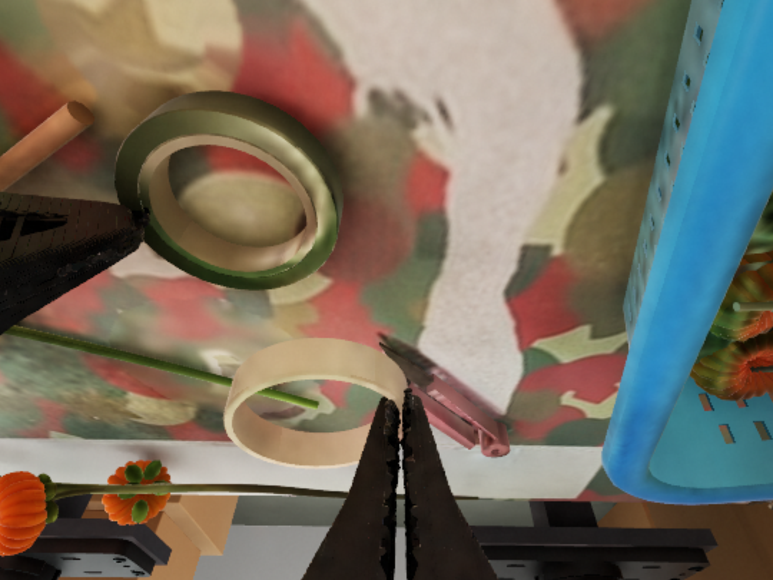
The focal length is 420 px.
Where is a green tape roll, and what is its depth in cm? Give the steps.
Pixel: (211, 115)
Endpoints: (153, 112), (313, 272)
Size in pixels = sqrt((313 - 153)^2 + (272 - 112)^2) = 226 px
True size: about 6.1 cm
Depth = focal length * true size / size in pixels = 420 * 6.1 / 226 = 11.3 cm
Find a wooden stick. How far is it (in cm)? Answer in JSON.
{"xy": [16, 165], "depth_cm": 11.9}
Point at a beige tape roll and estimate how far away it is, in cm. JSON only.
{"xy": [325, 357], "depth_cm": 10.2}
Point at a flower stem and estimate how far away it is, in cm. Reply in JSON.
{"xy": [25, 496], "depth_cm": 18.5}
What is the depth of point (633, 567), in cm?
34.2
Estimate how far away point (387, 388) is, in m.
0.105
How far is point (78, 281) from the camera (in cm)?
10.6
